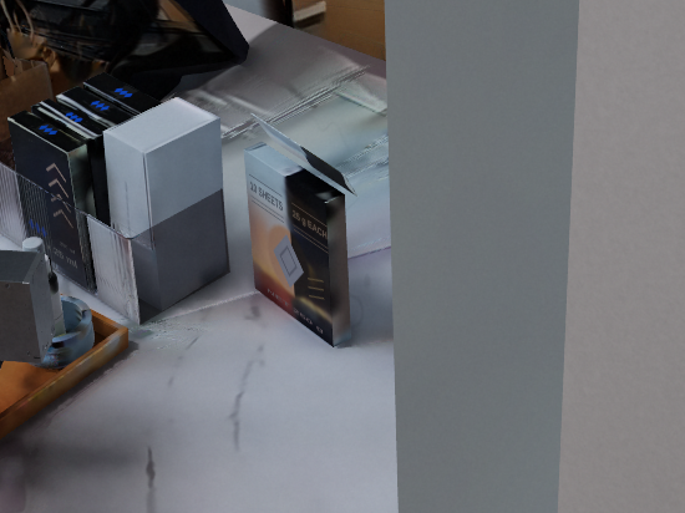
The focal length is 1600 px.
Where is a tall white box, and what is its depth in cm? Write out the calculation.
Pixel: (177, 151)
Edges: (108, 188), (220, 132)
Size in pixels = √((220 - 108)² + (188 - 132)²) = 125 px
Real size ≈ 12.3 cm
Depth = focal length · real size / size in pixels = 1600 · 12.3 / 125 = 157.4 cm
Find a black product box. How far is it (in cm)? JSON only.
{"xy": [44, 151], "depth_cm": 157.3}
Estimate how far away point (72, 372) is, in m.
1.484
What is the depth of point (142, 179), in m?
1.514
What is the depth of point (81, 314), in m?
1.532
